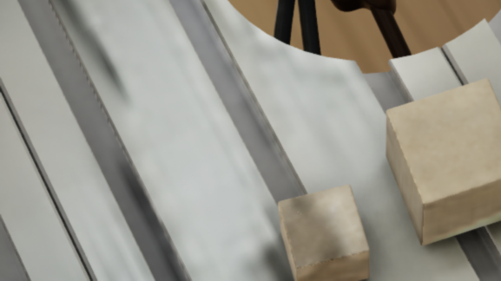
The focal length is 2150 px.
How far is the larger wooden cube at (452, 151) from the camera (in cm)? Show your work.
Physical size ≈ 4.1 cm
Endpoints: (433, 94), (478, 228)
Size in pixels = √((478 - 433)² + (228 - 94)²) = 141 px
Depth = focal length × physical size / size in pixels = 2150 × 4.1 / 141 = 62.5 cm
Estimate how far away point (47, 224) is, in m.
0.604
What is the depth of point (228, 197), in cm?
60.5
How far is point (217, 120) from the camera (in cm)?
61.6
